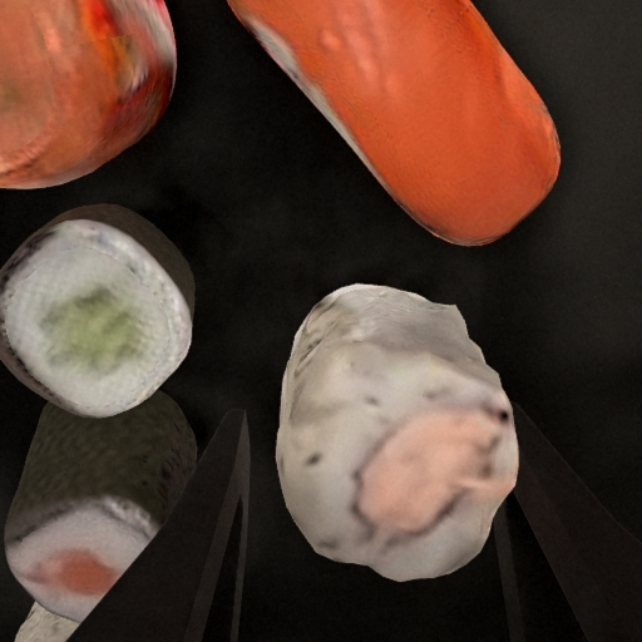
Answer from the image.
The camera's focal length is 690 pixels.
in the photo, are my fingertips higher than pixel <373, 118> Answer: nope
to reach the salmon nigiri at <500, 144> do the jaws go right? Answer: yep
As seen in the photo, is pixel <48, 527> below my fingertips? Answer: yep
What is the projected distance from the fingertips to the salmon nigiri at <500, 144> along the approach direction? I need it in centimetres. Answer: 1.0 centimetres
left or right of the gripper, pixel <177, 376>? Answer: left
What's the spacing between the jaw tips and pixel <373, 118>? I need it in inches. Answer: 2.3 inches
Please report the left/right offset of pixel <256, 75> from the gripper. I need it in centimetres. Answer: left: 2.0 centimetres
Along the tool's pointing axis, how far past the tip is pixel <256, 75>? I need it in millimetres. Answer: 34 millimetres
